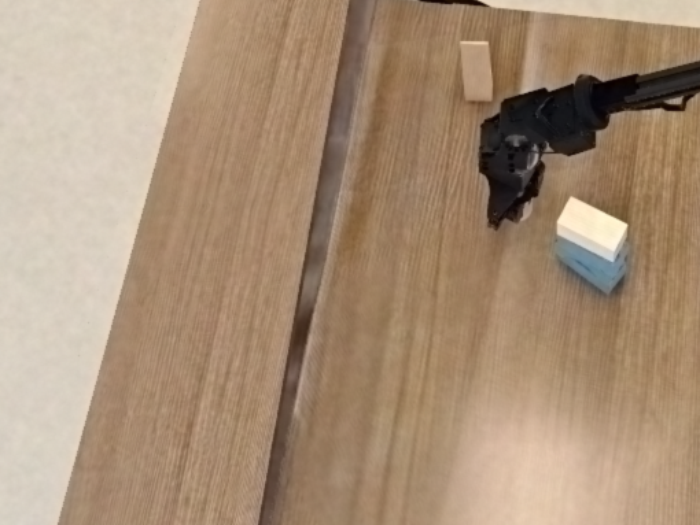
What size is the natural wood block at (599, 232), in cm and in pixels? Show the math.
True size ≈ 6.4 cm
Endpoints: (561, 213), (623, 244)
Size in pixels = √((623 - 561)² + (244 - 213)²) = 69 px
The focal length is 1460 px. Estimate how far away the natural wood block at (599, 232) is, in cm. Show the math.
Distance = focal length × true size / size in pixels = 1460 × 6.4 / 69 = 135.4 cm
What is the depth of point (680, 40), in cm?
156.9
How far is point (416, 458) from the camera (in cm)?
135.3
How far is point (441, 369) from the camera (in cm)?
139.4
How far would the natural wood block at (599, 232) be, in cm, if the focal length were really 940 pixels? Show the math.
Distance = focal length × true size / size in pixels = 940 × 6.4 / 69 = 87.2 cm
